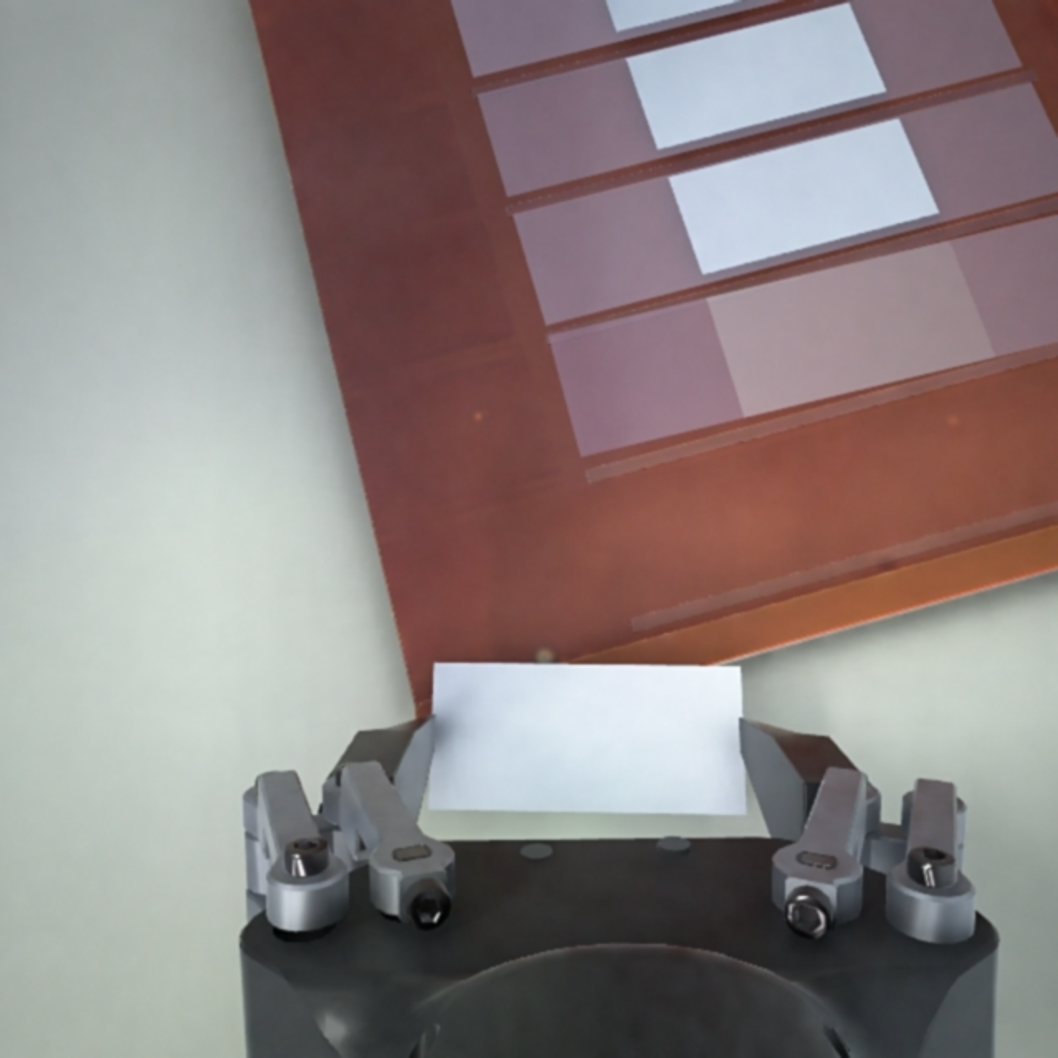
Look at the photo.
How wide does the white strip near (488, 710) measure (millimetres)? Approximately 35 millimetres.
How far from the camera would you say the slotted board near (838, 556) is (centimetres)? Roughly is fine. Approximately 26 centimetres.
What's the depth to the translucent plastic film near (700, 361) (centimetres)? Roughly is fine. Approximately 28 centimetres.
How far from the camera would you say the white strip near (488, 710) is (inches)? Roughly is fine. Approximately 9 inches.
